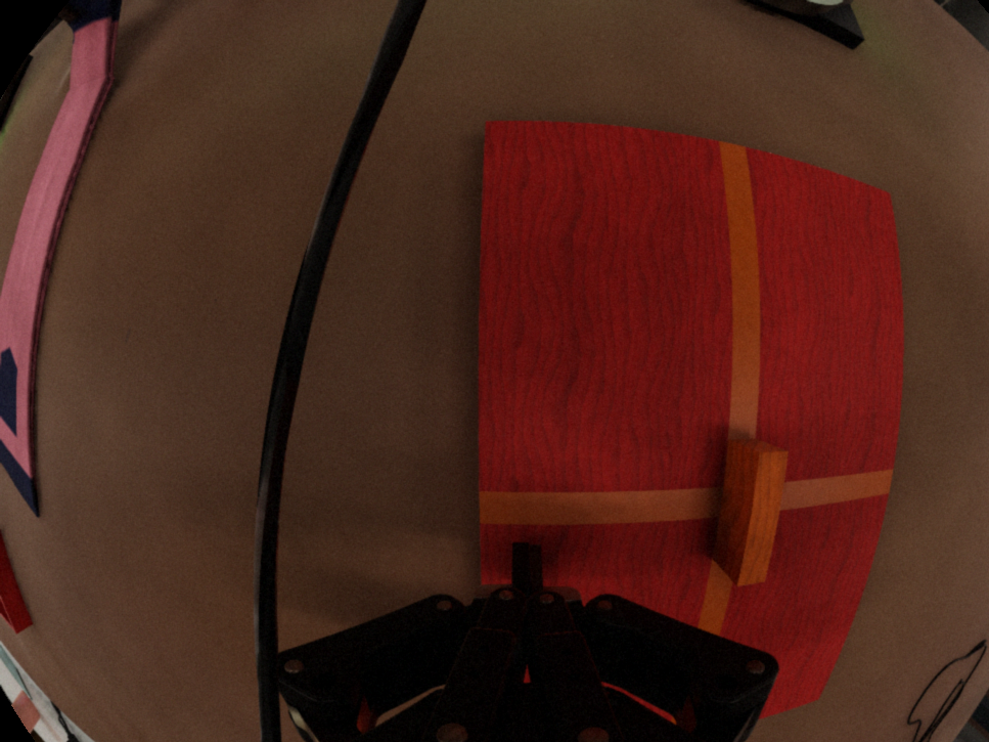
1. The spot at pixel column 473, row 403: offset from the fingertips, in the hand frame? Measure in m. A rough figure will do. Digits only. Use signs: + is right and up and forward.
[-0.02, 0.06, 0.02]
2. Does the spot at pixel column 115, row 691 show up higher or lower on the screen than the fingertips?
lower
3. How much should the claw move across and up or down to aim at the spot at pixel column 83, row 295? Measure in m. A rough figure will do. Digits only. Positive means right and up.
[-0.32, 0.14]
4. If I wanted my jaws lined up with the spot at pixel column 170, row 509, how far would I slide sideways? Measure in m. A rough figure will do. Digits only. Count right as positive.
-0.22
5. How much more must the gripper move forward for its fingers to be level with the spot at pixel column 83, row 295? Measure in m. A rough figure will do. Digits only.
0.03
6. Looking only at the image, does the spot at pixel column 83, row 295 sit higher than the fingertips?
yes
